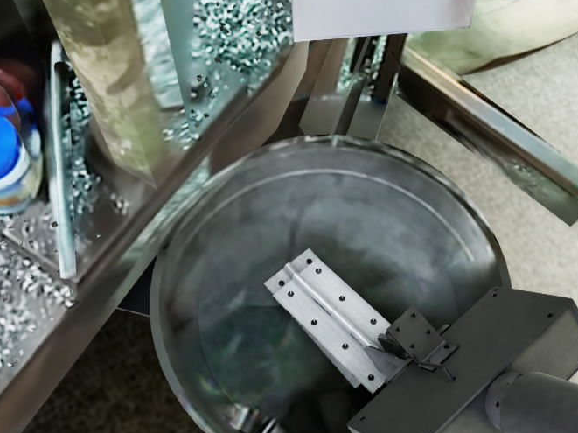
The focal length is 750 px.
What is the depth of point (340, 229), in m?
0.727
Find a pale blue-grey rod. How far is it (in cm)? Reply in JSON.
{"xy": [64, 177], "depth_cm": 55.3}
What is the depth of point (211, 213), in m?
0.691
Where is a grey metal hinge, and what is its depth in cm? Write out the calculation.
Position in the image: (362, 329)
Opposite edges: (322, 345), (365, 301)
Size in pixels = sqrt((365 - 322)^2 + (345 - 301)^2) = 62 px
Actual size ≈ 5.6 cm
Distance from the camera = focal length * actual size / size in pixels = 750 * 5.6 / 62 = 67.7 cm
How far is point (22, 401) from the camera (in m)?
0.554
